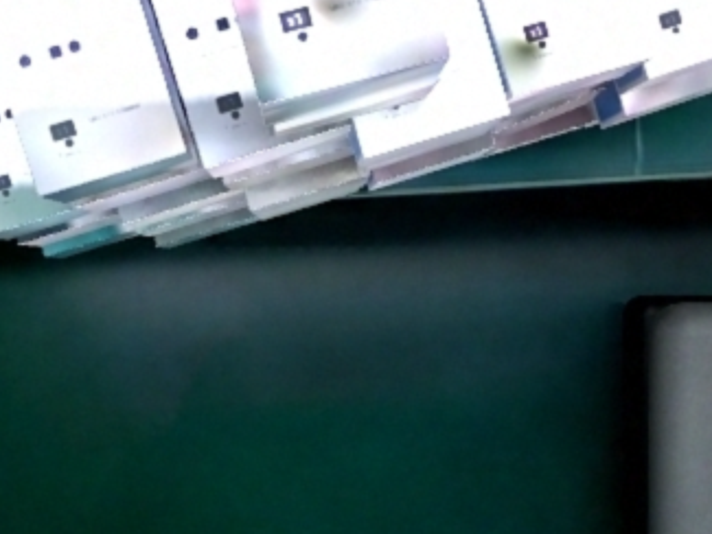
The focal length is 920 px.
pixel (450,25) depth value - 39 centimetres
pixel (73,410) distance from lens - 127 centimetres
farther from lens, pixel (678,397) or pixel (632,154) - pixel (678,397)
